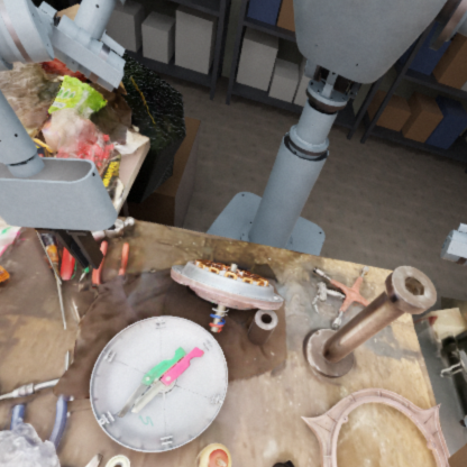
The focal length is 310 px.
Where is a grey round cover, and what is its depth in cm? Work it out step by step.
Pixel: (188, 404)
Endpoints: (89, 384), (227, 384)
Size in pixels = 227 - 89 = 138 px
Actual size ~ 20.4 cm
Depth = focal length * actual size / size in pixels = 310 * 20.4 / 138 = 45.8 cm
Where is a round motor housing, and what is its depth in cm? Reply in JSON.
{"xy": [243, 287], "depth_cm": 48.7}
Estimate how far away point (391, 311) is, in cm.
42.2
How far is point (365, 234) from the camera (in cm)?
215.2
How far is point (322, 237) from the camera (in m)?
1.536
